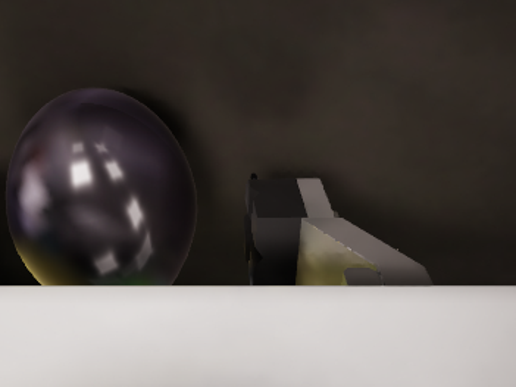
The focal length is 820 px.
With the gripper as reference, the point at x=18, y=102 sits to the left.
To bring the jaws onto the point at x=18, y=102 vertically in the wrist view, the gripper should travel 0.013 m up.
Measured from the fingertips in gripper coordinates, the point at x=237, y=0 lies 0.027 m right, 0.041 m up and 0.013 m forward.
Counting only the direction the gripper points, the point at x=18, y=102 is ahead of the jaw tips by 0.023 m.
